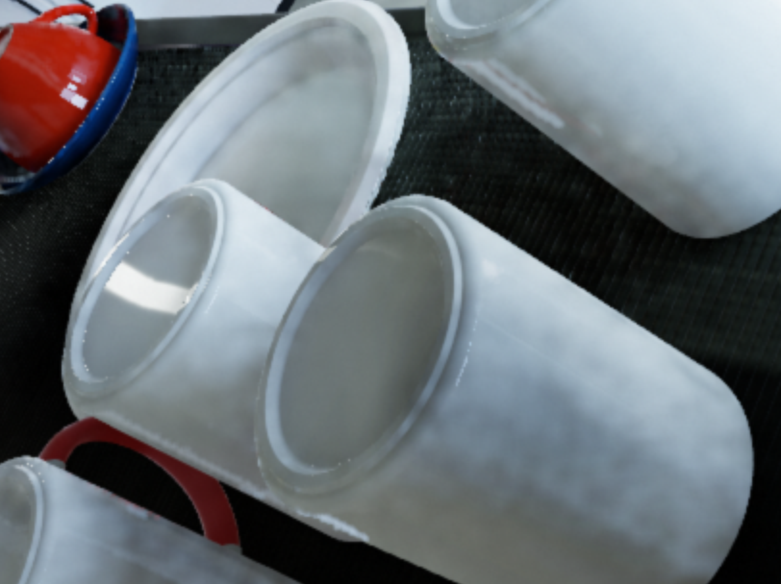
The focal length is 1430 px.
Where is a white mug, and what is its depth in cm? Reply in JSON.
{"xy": [412, 365], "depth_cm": 31.7}
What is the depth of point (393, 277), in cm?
33.8
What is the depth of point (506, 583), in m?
0.347
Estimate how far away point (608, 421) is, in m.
0.337
